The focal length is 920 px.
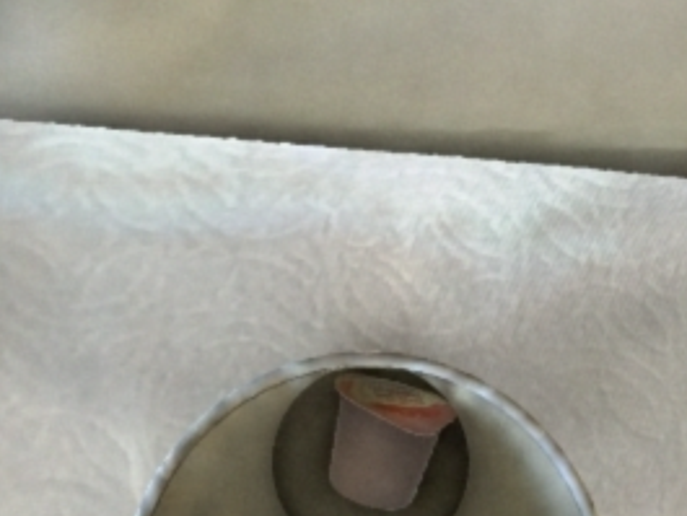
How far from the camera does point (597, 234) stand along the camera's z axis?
0.27m

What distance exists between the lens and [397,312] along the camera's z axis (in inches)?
11.05

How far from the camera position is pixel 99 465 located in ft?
0.94

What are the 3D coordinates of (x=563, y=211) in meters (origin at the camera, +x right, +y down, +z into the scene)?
(0.065, -0.014, 0.268)

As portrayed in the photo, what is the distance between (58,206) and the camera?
0.28 metres

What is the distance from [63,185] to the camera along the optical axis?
0.903 ft

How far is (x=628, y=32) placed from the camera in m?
0.28

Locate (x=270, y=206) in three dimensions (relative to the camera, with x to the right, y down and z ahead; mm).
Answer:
(-21, -16, 274)

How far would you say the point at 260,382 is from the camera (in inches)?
6.66

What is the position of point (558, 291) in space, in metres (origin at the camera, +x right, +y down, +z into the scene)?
(0.065, 0.010, 0.277)

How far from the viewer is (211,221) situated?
27.7 cm

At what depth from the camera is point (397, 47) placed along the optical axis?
281 millimetres
